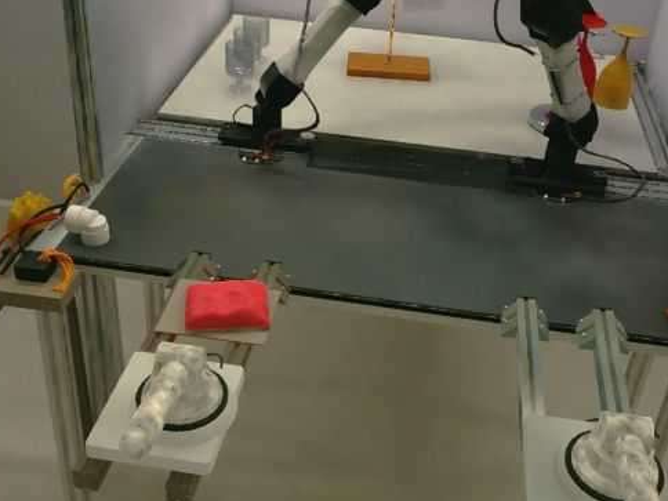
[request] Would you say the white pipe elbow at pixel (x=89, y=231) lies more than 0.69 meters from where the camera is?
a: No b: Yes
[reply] b
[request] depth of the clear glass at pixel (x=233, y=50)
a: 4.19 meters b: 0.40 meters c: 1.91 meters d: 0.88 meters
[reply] c
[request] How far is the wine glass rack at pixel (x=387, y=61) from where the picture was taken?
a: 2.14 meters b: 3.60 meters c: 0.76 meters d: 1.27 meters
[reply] a
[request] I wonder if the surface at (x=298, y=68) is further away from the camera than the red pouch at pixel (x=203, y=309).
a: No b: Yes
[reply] b
